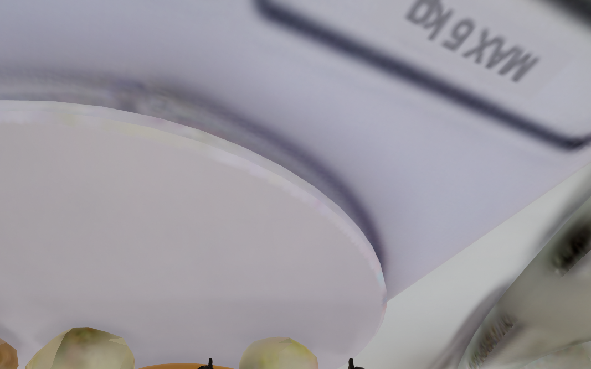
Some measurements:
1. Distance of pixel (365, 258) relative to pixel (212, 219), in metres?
approx. 0.030 m
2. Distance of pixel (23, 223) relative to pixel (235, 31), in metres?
approx. 0.050 m
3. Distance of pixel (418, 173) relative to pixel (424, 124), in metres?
approx. 0.011 m
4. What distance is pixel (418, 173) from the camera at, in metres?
approx. 0.072 m
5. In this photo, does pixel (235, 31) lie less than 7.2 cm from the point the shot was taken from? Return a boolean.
true
